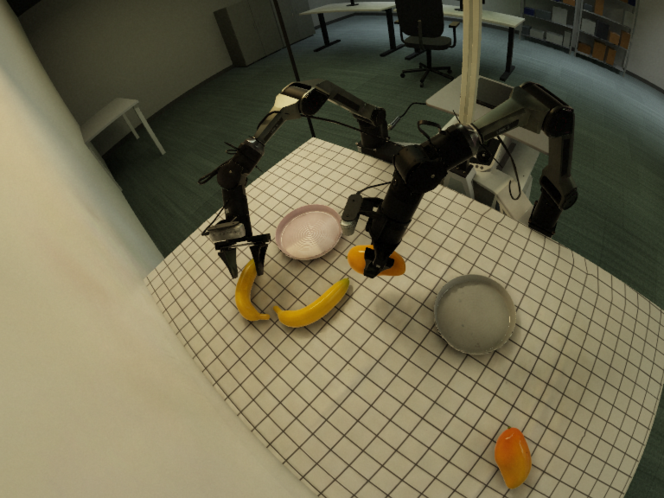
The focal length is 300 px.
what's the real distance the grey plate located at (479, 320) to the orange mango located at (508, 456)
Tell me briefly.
roughly 291 mm
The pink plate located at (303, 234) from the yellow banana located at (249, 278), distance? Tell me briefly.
Around 190 mm.
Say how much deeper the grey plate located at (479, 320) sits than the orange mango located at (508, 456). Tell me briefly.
The grey plate located at (479, 320) is 209 mm farther back.
